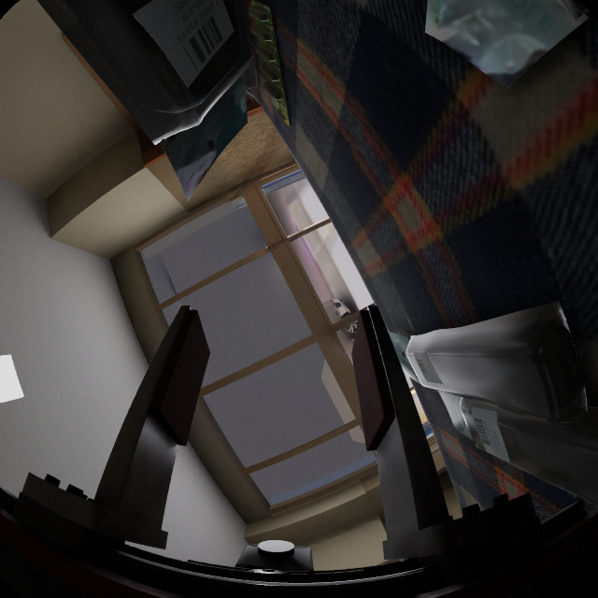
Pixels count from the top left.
[INFO] true distance the packaged remote at (540, 369) to the green battery card at (265, 49): 32 cm
[INFO] the spot at (165, 413) z-depth: 7 cm
[INFO] the green battery card at (265, 49) depth: 20 cm
[INFO] the spot at (379, 450) depth (from camera): 7 cm
[INFO] direct distance the spot at (379, 450)–the spot at (375, 148): 17 cm
[INFO] Euclidean distance the spot at (393, 195) to the spot at (165, 413): 18 cm
[INFO] the packaged remote at (540, 369) z-depth: 8 cm
[INFO] the spot at (393, 195) depth value: 17 cm
